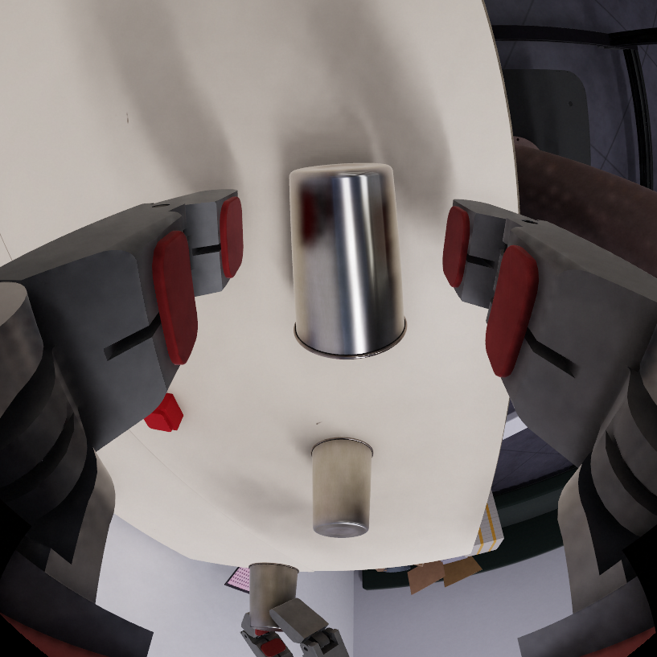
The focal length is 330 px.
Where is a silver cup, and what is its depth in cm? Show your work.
Position in the image: (360, 296)
Endpoints: (345, 163), (351, 359)
Size in the image = sqrt((351 - 345)**2 + (359 - 163)**2) = 196 px
True size ~ 8.6 cm
Distance = focal length * true size / size in the image = 330 * 8.6 / 196 = 14.5 cm
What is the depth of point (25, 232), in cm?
18.1
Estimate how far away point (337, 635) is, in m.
0.182
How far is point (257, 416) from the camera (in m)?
0.263
